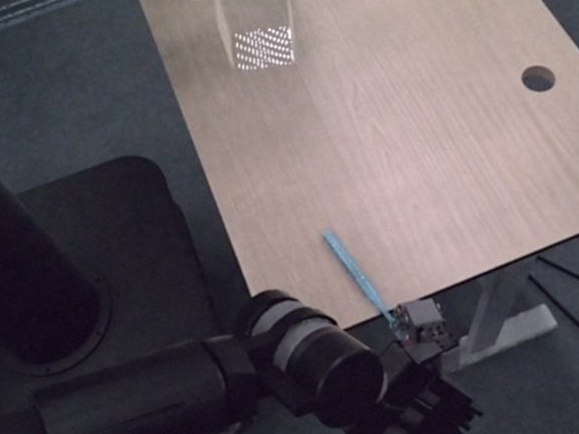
Question: How far back from the lens is the clear plastic cup seen at 260,29? No need to be exact.
Answer: 117 cm

Question: Could you estimate how far the light blue toothbrush seen at 362,284 is from the camera? No need to be exact.
Answer: 94 cm

Question: point 133,278 or point 234,211 nearer to camera
Answer: Point 234,211

